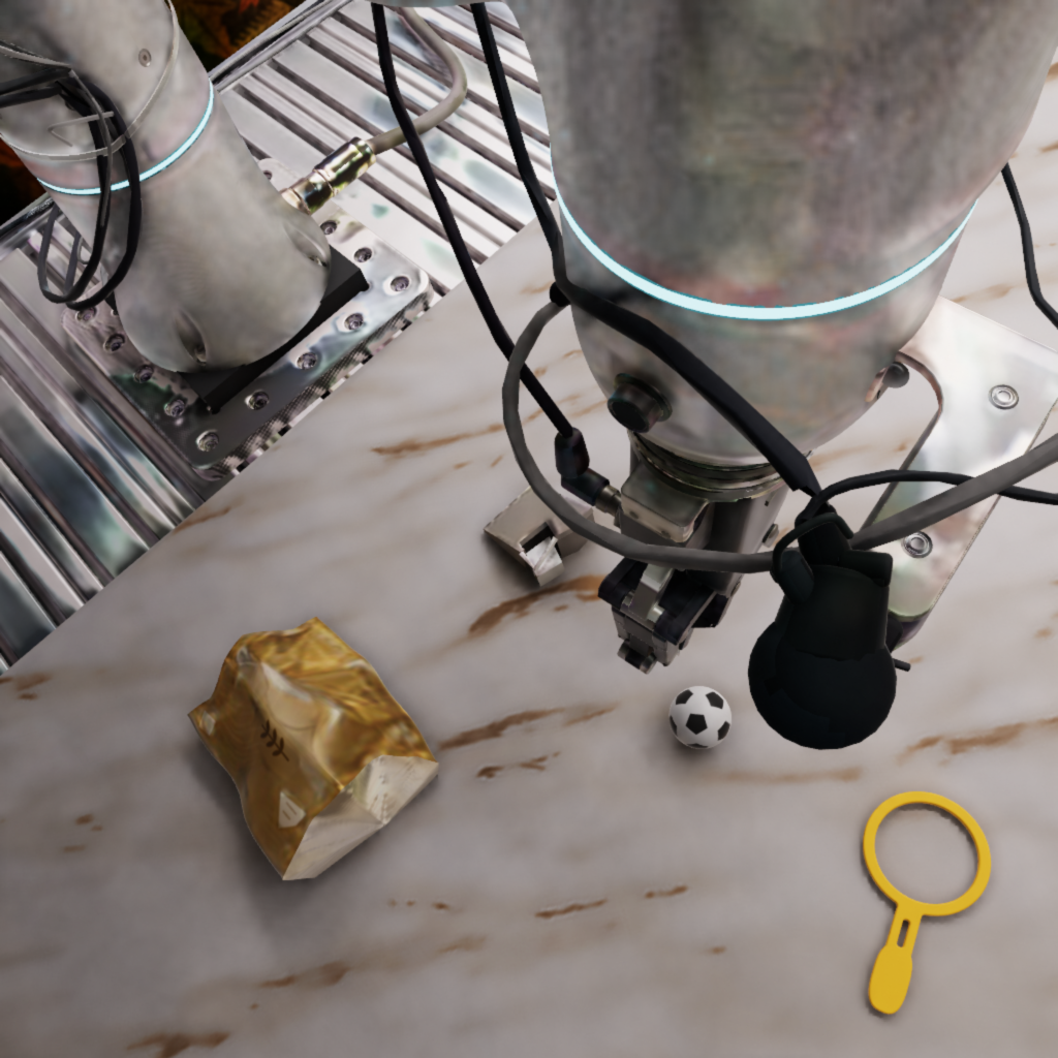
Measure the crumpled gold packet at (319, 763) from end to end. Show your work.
True span ≈ 13.5 cm
Endpoints: (233, 646), (372, 834)
Span in pixels = √((372 - 233)² + (834 - 646)²) = 234 px
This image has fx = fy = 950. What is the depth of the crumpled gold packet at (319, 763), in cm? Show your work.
Distance from the camera = focal length · true span / span in pixels = 950 · 13.5 / 234 = 54.8 cm
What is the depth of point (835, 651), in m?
0.182
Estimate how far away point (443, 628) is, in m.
0.596
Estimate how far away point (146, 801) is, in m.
0.578
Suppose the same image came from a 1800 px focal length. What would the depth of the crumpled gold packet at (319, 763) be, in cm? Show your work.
Distance from the camera = focal length · true span / span in pixels = 1800 · 13.5 / 234 = 103.8 cm
